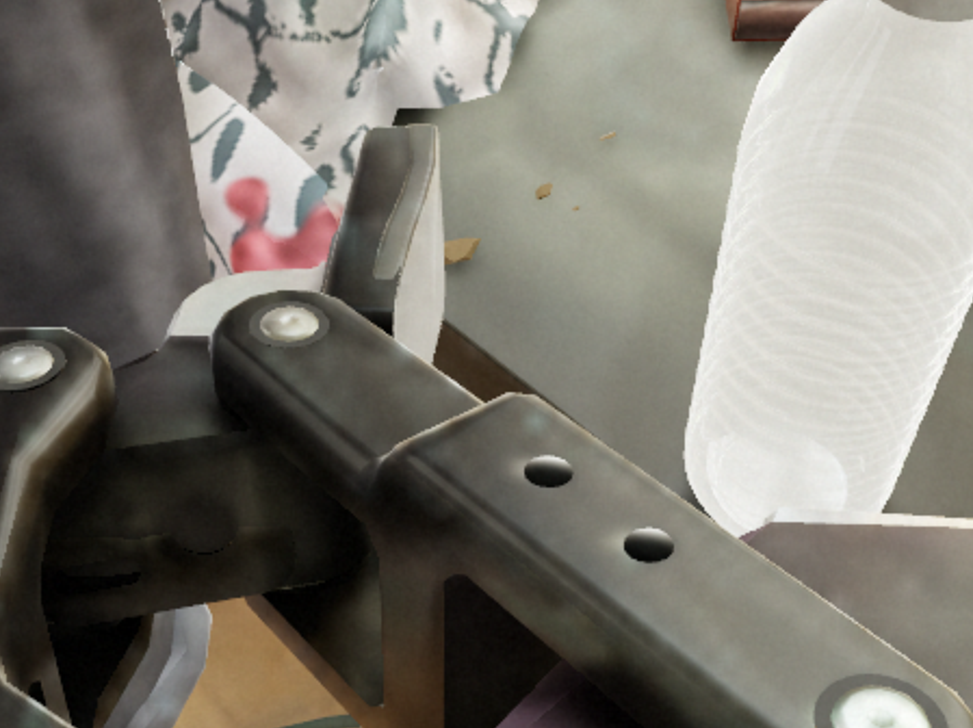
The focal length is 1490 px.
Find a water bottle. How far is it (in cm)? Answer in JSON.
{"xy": [872, 159], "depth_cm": 29.3}
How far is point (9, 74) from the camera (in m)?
0.187
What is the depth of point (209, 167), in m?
0.487
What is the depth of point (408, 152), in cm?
14.3
